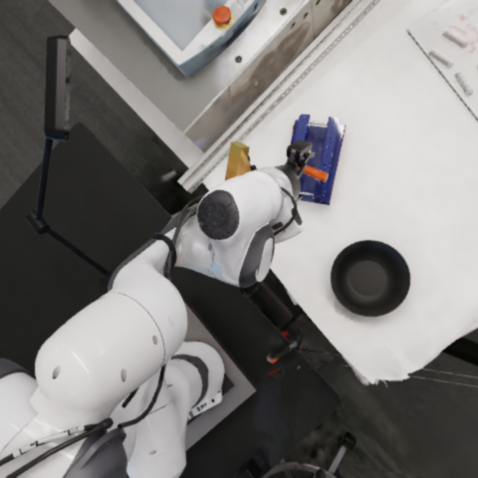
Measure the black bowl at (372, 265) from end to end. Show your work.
Actual size ≈ 16.9 cm
Edge pixels: (330, 278), (410, 278)
Size in the image = 410 - 330 = 80 px
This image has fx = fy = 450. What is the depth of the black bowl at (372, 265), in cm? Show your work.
Distance from the camera = focal length × actual size / size in the image = 450 × 16.9 / 80 = 95.1 cm
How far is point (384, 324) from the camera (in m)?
1.023
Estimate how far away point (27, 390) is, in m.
0.466
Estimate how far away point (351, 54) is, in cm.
110.8
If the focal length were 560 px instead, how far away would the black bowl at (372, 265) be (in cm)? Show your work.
Distance from the camera = focal length × actual size / size in the image = 560 × 16.9 / 80 = 118.3 cm
